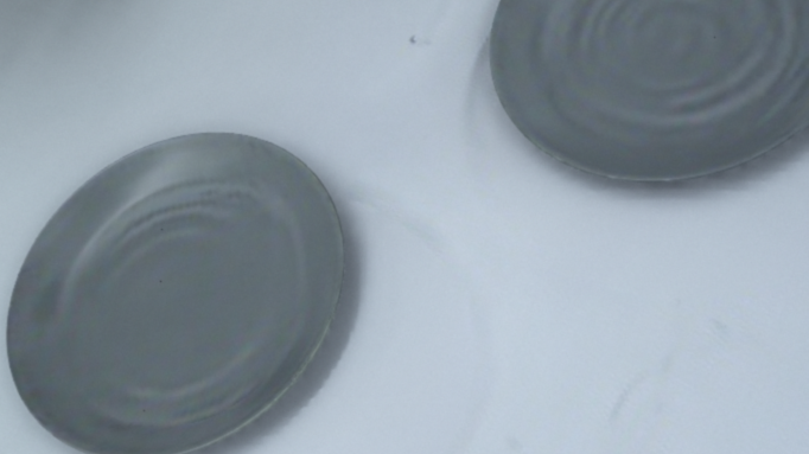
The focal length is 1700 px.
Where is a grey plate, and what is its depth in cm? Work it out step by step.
Location: (234, 314)
Edges: (33, 416), (319, 177)
Span in pixels = sqrt((319 - 33)^2 + (416 - 177)^2) = 373 px
Actual span: about 18.4 cm
Distance = focal length * actual span / span in pixels = 1700 * 18.4 / 373 = 83.9 cm
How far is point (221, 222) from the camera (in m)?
0.879
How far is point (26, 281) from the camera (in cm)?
88.4
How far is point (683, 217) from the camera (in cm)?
79.8
